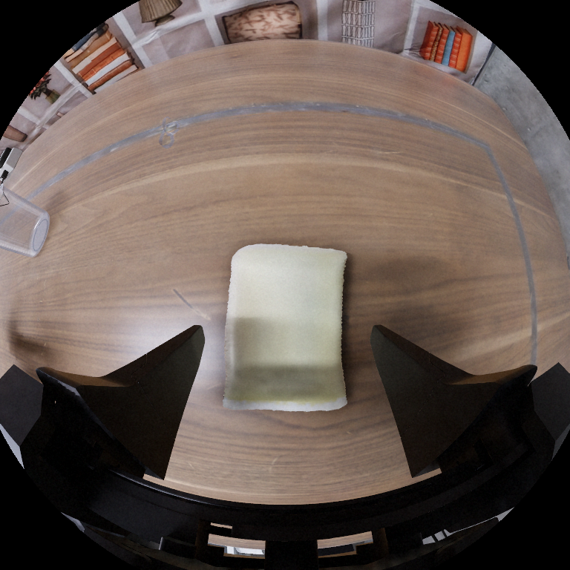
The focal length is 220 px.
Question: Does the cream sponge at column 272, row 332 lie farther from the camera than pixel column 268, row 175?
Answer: no

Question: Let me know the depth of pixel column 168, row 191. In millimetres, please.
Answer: about 164 mm

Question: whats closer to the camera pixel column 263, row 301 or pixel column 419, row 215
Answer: pixel column 263, row 301

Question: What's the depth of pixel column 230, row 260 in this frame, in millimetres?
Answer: about 154 mm

